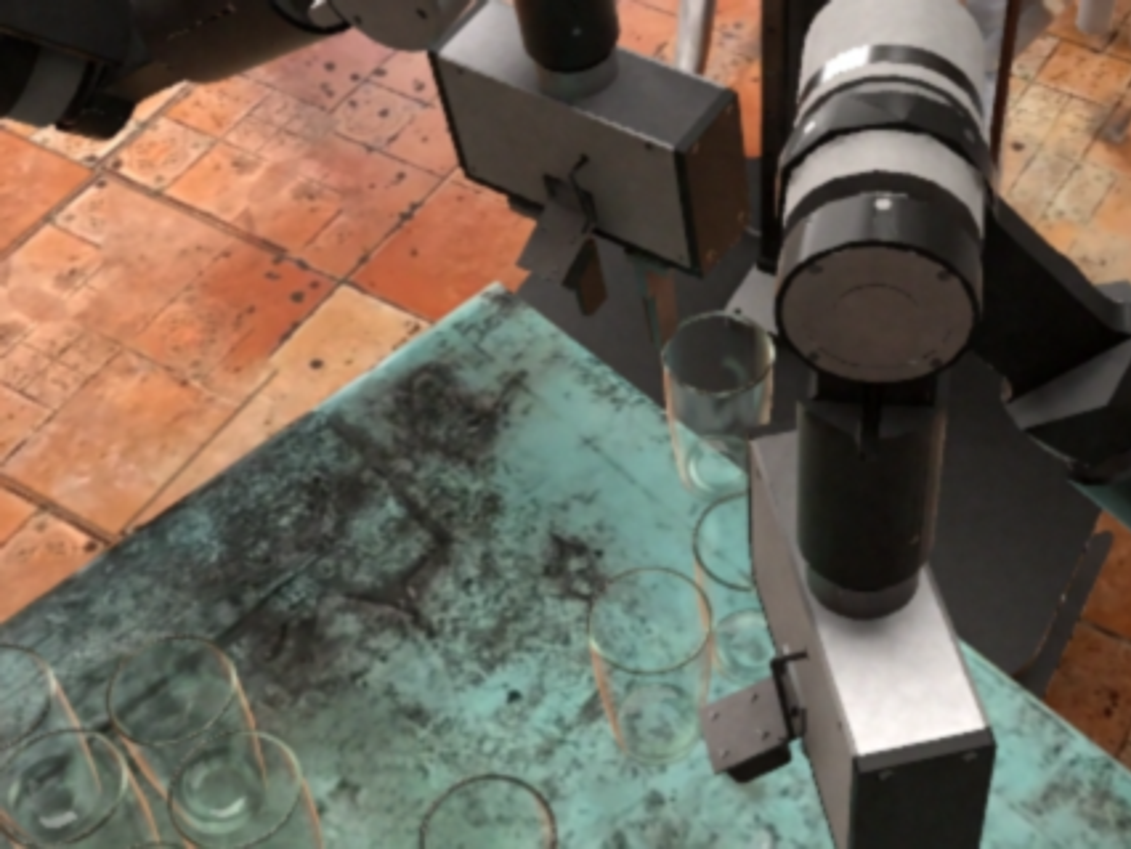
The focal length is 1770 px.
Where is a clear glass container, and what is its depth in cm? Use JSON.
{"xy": [168, 699], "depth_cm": 88.4}
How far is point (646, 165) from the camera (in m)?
0.774
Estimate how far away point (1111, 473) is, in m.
0.551
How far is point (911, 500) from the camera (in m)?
0.518
